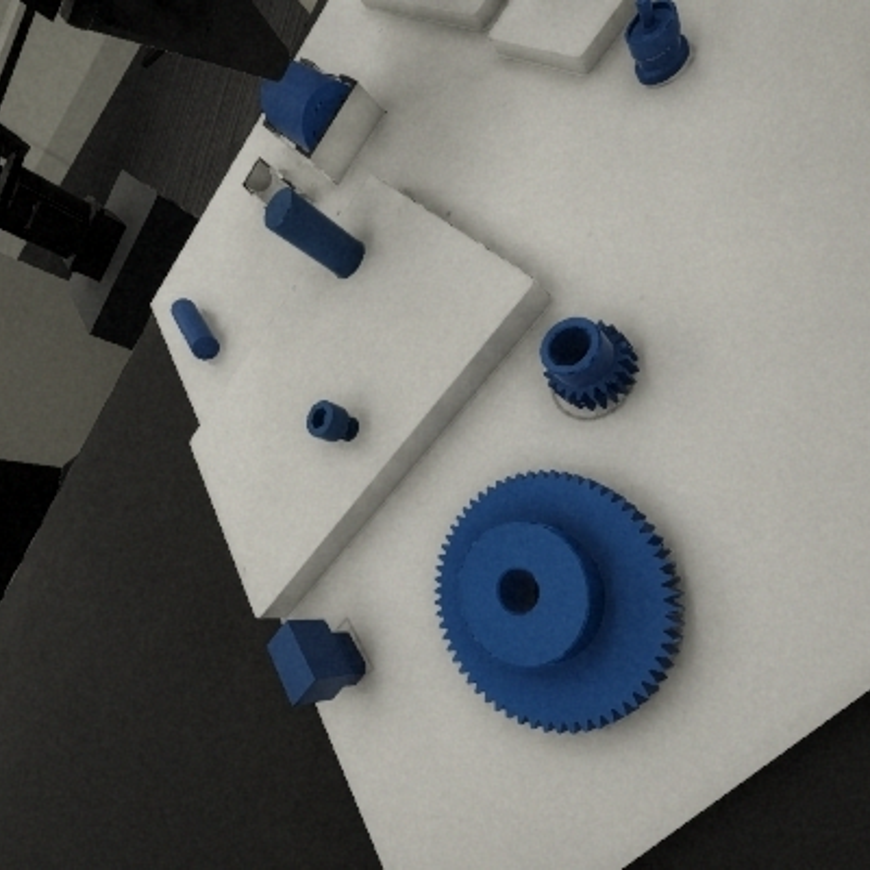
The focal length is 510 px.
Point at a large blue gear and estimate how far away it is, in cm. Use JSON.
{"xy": [566, 647], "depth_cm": 11.0}
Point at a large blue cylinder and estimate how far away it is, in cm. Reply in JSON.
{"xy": [296, 103], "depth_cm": 22.7}
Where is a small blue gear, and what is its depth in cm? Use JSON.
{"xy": [594, 355], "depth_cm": 12.2}
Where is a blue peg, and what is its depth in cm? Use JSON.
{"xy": [290, 227], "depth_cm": 17.7}
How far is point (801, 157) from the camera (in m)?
0.123
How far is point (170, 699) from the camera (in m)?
0.241
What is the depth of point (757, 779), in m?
0.105
